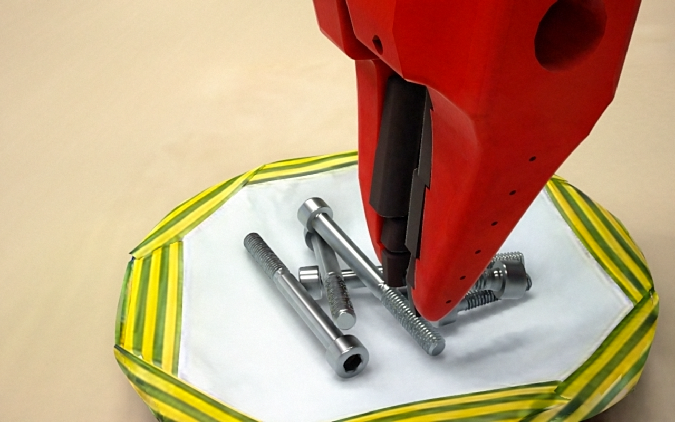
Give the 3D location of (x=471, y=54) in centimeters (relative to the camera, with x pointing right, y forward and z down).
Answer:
(2.3, 14.2, -2.7)

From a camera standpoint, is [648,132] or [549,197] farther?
[648,132]

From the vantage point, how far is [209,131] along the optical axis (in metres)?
0.381

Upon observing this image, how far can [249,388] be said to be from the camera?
0.204 metres

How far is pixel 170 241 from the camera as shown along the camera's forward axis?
24.9 centimetres

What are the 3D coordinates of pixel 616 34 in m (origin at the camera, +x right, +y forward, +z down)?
(0.049, 0.147, -0.031)

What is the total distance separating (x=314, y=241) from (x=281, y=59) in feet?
0.732

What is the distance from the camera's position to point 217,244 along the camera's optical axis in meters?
0.256

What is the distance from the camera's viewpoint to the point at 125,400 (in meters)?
0.228

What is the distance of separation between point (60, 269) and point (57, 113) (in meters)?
0.150

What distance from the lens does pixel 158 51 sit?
486 millimetres

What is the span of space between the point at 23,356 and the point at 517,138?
169mm

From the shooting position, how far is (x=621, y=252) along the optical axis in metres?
0.225

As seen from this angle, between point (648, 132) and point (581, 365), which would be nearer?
point (581, 365)

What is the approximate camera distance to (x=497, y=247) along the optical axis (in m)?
0.181

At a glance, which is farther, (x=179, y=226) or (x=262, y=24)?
(x=262, y=24)
